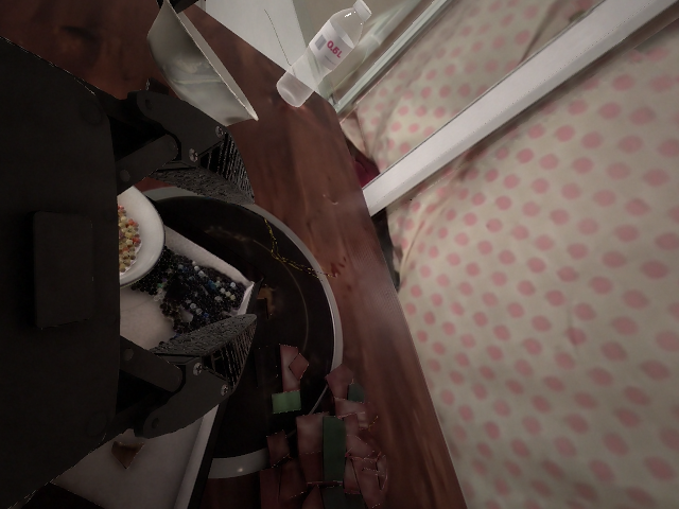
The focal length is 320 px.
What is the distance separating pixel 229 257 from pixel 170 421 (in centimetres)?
24.4

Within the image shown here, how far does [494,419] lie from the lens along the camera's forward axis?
1.845 feet

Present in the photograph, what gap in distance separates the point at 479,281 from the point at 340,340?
314 mm

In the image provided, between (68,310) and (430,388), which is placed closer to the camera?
(68,310)

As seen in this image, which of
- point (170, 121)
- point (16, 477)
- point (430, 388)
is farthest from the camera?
point (430, 388)

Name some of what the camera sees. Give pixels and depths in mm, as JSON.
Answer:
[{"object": "green offcut", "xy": [329, 446], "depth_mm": 332}, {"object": "clear water bottle", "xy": [331, 41], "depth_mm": 592}]

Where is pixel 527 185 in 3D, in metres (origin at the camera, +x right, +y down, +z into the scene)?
(0.332, -0.122, 0.567)

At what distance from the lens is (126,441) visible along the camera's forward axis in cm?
23.7

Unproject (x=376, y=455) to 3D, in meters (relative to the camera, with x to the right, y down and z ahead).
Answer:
(0.042, 0.232, 0.372)

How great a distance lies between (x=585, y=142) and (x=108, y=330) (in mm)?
663

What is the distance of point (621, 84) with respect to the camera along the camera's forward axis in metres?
0.497

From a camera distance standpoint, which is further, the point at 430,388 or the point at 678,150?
the point at 430,388

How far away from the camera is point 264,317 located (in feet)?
1.253

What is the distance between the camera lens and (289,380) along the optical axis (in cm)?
36.1

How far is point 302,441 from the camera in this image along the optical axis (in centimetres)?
32.0

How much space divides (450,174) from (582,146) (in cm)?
22.7

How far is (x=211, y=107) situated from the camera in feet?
0.853

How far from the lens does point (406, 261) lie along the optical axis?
725 millimetres
